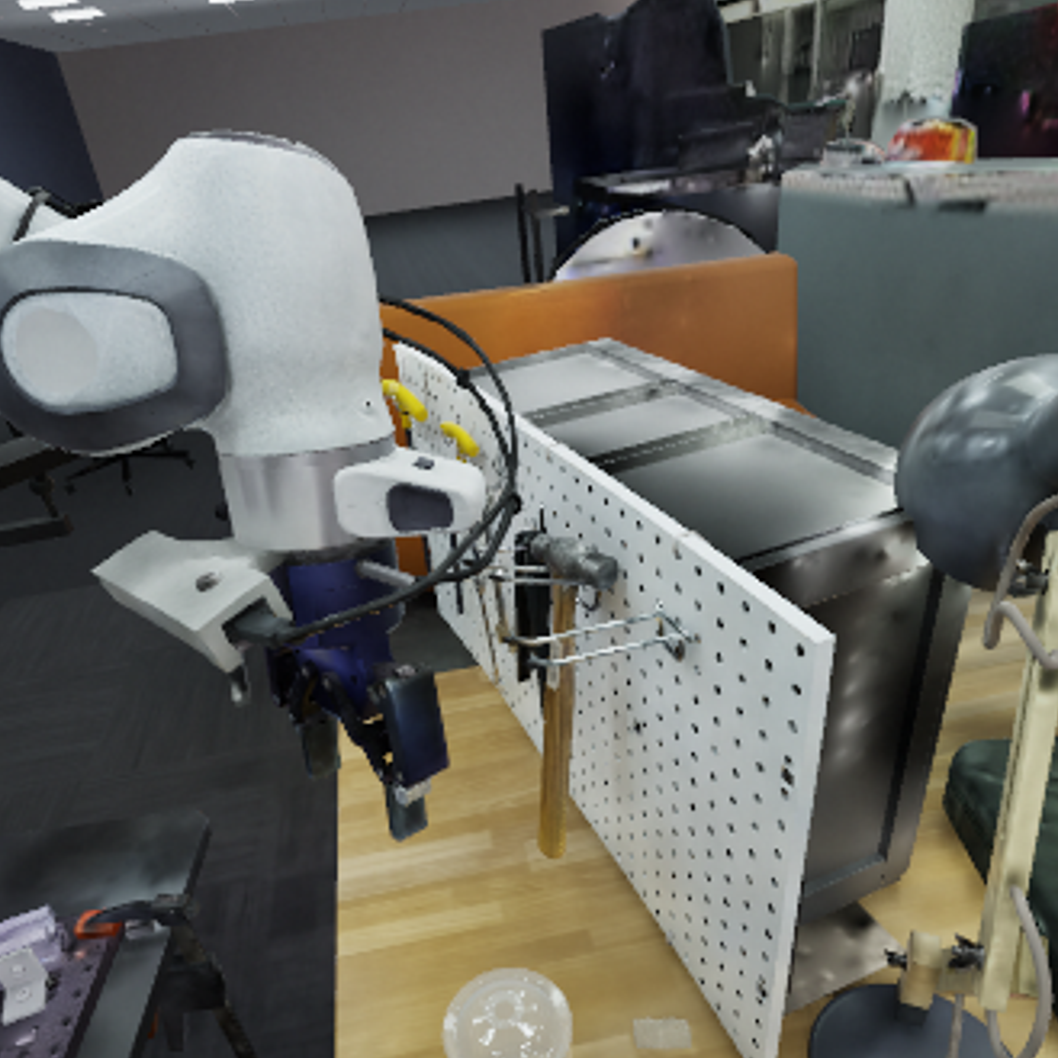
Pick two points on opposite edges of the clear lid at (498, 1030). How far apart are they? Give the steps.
True size ≈ 9.1 cm
Endpoints: (444, 1030), (572, 1030)
Apparent size = 572 - 444 = 128 px
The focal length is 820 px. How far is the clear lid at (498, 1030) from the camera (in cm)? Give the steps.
Depth = focal length * true size / apparent size = 820 * 9.1 / 128 = 58.3 cm
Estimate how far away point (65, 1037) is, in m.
0.668
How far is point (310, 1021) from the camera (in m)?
1.538
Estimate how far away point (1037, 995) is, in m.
0.416
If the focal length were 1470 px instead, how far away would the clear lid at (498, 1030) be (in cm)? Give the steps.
Depth = focal length * true size / apparent size = 1470 * 9.1 / 128 = 104.5 cm
